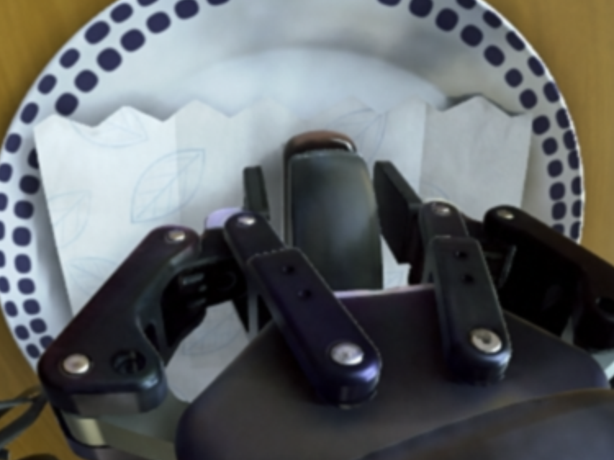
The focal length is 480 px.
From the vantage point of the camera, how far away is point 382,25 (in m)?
0.154

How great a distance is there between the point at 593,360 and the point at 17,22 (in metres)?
0.203

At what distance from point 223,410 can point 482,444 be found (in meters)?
0.046

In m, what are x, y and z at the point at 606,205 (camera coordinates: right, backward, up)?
(0.159, -0.218, 0.007)

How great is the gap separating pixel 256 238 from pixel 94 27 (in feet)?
0.289

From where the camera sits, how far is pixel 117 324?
0.087 m

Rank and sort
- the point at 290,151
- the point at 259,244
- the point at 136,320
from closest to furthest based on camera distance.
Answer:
1. the point at 136,320
2. the point at 259,244
3. the point at 290,151

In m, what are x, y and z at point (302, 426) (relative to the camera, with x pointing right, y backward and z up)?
(0.000, -0.073, -0.032)

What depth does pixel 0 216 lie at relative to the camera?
0.513 feet

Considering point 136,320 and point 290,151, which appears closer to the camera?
point 136,320

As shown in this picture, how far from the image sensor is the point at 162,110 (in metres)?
0.161

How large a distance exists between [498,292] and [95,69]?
0.486ft

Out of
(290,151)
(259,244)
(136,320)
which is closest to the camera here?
(136,320)

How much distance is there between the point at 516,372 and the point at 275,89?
0.124 metres

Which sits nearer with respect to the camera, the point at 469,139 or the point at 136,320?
the point at 136,320

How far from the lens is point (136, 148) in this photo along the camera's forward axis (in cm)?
15.9

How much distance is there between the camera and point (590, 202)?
21.5 centimetres

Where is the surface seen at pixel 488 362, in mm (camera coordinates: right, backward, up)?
(32, -78, -24)

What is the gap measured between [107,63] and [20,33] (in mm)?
42

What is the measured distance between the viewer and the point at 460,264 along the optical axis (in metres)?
0.102

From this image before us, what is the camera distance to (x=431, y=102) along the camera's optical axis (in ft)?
0.576

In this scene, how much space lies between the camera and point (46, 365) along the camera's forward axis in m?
0.075
